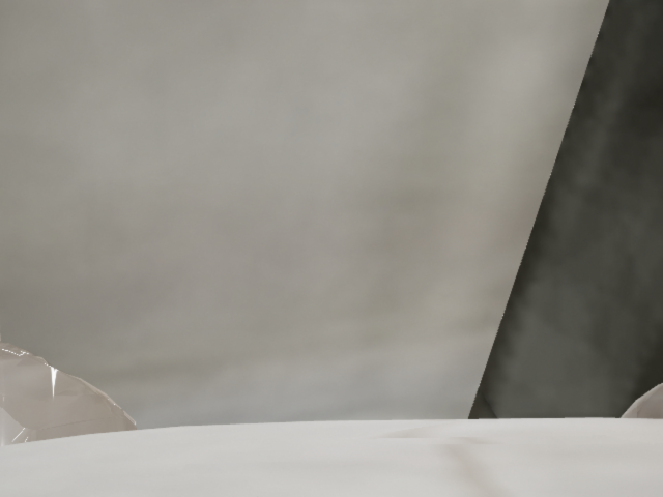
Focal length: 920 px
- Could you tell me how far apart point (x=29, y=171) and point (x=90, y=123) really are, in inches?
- 0.4 in
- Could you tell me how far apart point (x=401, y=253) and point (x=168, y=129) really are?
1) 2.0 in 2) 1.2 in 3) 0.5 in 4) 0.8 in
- 1
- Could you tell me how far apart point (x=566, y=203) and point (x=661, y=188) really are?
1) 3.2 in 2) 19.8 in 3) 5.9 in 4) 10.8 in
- 1
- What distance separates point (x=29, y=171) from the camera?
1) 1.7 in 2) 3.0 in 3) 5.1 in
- 3
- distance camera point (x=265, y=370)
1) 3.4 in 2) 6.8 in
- 2
